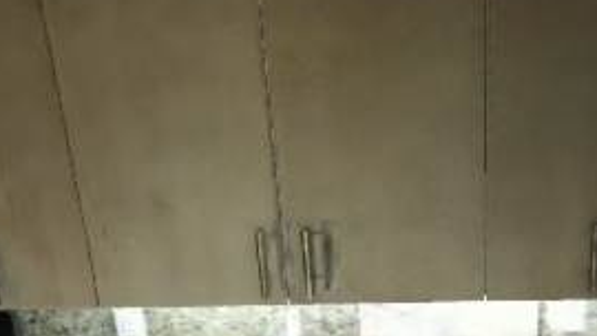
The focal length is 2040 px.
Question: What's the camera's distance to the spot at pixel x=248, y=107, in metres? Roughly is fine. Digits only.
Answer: 3.9

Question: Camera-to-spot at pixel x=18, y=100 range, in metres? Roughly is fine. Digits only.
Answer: 3.9

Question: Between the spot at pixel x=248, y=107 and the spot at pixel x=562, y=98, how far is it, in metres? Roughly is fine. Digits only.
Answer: 0.6

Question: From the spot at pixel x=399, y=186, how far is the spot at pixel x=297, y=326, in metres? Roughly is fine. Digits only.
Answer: 0.6

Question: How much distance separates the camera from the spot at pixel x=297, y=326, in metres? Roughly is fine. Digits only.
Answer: 4.6

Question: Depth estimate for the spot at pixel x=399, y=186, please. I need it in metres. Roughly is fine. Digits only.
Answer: 4.1

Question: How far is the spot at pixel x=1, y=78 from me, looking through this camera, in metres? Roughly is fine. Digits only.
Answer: 3.9

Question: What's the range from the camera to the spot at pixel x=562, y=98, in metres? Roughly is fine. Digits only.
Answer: 3.9

